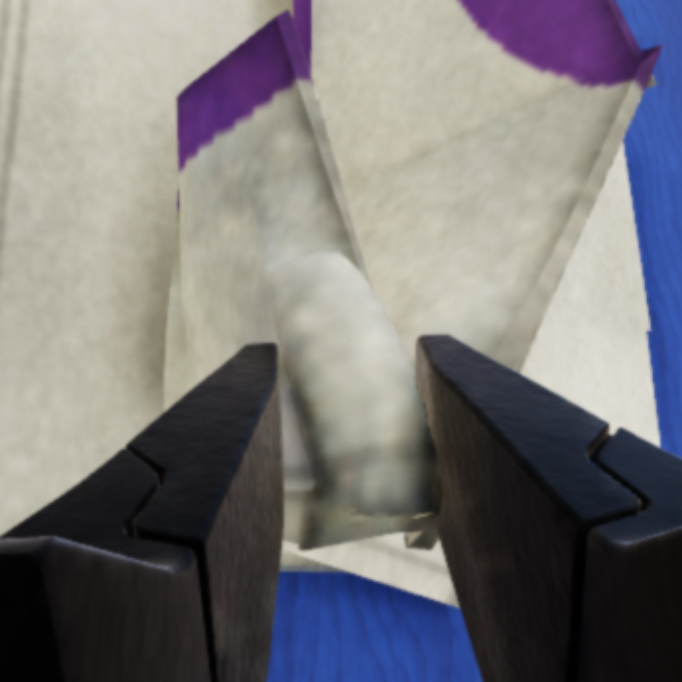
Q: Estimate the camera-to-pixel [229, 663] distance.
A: 2.7 inches.
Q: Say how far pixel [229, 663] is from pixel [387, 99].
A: 5.2 inches.
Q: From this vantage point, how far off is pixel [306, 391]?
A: 3.7 inches.
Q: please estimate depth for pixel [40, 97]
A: 7.1 inches.
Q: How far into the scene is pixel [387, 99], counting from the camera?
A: 6.9 inches.
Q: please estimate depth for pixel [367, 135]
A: 6.9 inches.
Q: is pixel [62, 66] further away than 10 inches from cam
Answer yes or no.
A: No.
